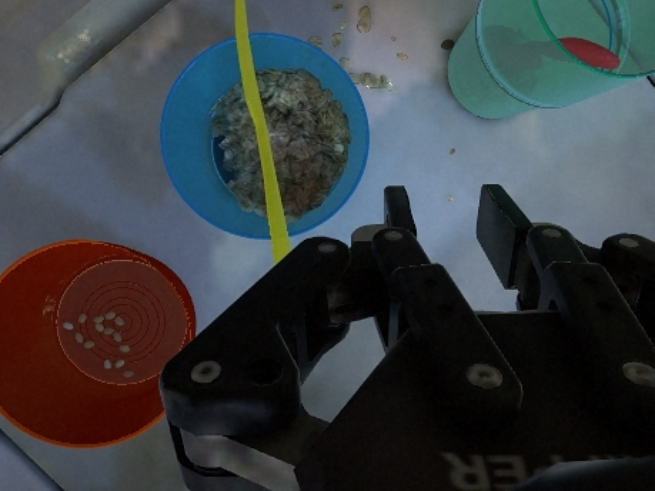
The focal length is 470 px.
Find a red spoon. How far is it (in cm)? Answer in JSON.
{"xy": [602, 59], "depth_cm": 18.1}
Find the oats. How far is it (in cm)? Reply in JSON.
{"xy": [331, 112], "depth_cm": 29.8}
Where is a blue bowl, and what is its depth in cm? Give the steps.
Pixel: (203, 196)
Endpoints: (192, 59), (222, 229)
Apparent size = √((222 − 192)² + (229 − 59)²) = 173 px
Actual size ≈ 9.8 cm
Depth = focal length × actual size / apparent size = 470 × 9.8 / 173 = 26.6 cm
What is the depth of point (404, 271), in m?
0.102
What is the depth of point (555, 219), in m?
0.341
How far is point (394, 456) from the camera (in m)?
0.069
